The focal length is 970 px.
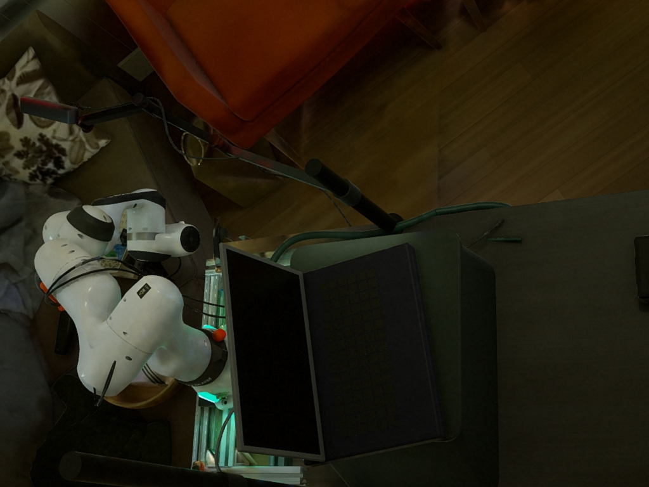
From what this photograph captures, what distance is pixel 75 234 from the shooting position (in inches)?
79.60

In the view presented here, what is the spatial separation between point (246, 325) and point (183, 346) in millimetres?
277

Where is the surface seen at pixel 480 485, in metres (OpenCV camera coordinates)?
(0.291, 0.452, 1.805)

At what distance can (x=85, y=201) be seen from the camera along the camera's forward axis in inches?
115.77

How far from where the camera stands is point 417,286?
5.784ft

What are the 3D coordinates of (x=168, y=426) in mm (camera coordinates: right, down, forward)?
(-413, 486, 2566)

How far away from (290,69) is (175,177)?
1.906 feet

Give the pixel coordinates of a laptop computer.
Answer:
(367, 366)

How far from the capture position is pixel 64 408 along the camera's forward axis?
2.71 meters

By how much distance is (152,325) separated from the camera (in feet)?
5.89

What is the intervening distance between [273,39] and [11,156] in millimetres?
889

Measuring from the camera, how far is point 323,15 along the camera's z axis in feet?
8.84

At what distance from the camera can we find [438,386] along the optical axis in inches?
67.52

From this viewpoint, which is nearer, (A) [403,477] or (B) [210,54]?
(A) [403,477]

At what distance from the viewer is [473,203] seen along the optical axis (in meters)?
2.05

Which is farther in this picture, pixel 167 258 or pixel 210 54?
pixel 210 54

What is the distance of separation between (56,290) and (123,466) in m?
0.73

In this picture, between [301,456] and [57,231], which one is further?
[57,231]
